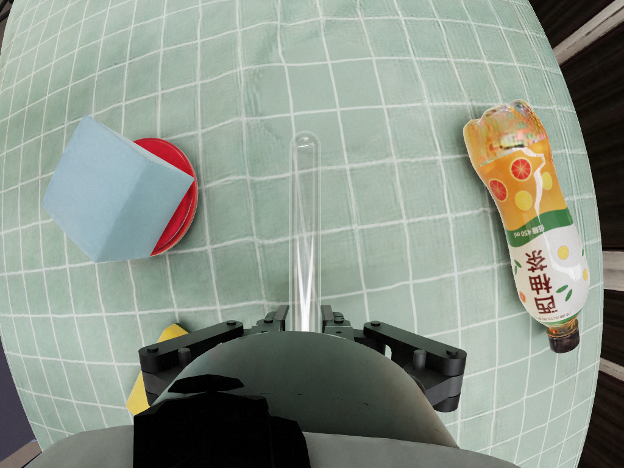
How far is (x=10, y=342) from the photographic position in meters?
0.234

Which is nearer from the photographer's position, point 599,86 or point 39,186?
point 39,186

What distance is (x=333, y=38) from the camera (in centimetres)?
23.7

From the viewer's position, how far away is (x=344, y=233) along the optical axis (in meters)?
0.234

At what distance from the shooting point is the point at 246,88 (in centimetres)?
23.3

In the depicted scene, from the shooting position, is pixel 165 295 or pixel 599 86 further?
pixel 599 86

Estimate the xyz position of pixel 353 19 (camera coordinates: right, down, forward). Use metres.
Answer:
(0.038, -0.195, 0.239)

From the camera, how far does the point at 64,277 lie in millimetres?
235

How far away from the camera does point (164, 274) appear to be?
9.26 inches

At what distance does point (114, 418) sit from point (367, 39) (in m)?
0.432

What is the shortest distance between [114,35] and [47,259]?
241mm

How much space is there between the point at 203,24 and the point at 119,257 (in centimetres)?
22.4

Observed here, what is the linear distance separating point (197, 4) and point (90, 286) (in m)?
0.290

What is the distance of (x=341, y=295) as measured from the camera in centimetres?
23.3

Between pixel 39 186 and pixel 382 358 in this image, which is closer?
pixel 382 358

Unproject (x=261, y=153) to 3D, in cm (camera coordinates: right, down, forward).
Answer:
(-3.8, -6.1, 23.2)

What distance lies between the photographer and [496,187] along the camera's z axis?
0.650 ft
